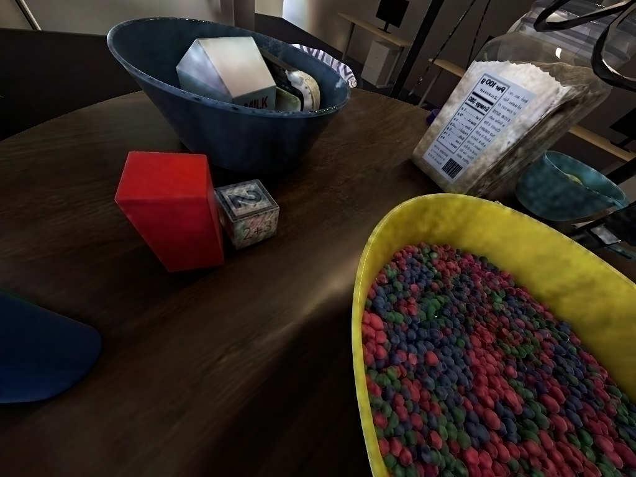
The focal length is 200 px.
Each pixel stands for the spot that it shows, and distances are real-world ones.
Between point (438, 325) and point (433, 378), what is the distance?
24 millimetres

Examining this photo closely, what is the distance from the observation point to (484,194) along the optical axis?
9.85 inches

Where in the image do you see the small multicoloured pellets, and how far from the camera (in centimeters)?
(443,257), 12.8 centimeters

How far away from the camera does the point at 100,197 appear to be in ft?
0.44

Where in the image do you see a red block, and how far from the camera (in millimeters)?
(155,190), 79 millimeters

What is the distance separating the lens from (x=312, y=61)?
216 millimetres

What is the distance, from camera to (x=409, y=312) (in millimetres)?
103

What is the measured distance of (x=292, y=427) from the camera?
9.3cm

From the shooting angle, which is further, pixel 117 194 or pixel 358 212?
pixel 358 212

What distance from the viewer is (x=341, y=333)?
12.2 centimetres

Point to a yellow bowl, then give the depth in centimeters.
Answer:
[594, 288], 11.6 centimeters

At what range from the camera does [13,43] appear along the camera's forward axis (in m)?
0.74

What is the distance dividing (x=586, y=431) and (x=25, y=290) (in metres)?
0.27

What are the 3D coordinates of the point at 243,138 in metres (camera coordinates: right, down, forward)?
(-0.052, -0.069, 0.141)

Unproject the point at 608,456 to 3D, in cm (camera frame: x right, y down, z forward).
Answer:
(12.0, 9.0, 8.4)

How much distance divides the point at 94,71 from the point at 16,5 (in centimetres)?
32.8

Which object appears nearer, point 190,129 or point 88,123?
point 190,129

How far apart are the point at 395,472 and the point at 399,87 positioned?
1.26 metres

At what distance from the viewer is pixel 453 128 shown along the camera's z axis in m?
0.22

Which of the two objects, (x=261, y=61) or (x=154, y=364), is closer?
(x=154, y=364)
